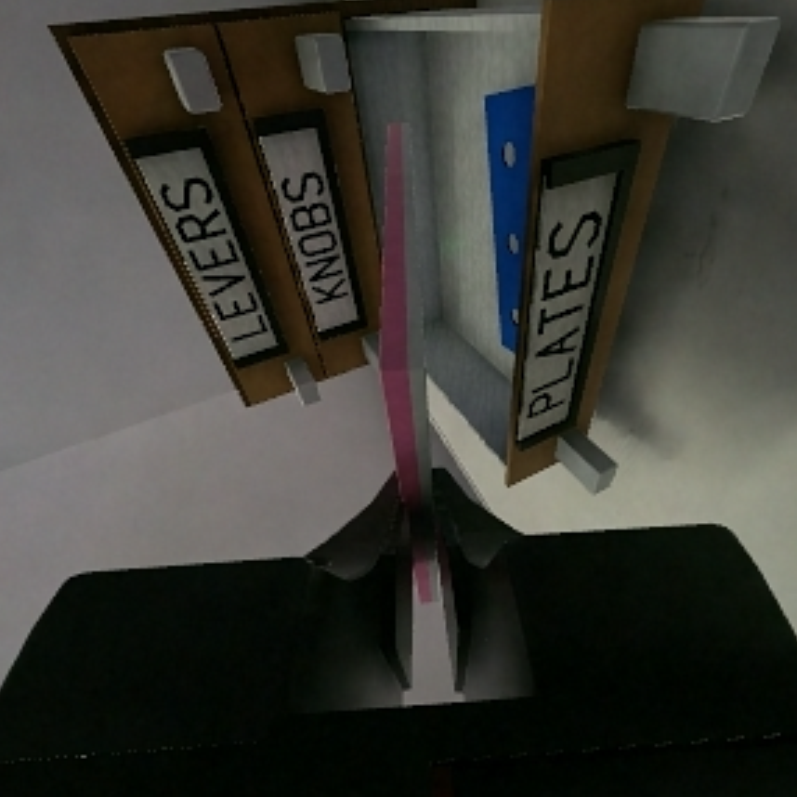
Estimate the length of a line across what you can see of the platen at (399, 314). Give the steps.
Actual size ≈ 15.8 cm
Opposite edges: (387, 122), (416, 585)
Size in the image = √((416 − 387)² + (585 − 122)²) = 464 px
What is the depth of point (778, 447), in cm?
18.2
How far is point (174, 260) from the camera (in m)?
0.244
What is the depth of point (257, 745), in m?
0.027
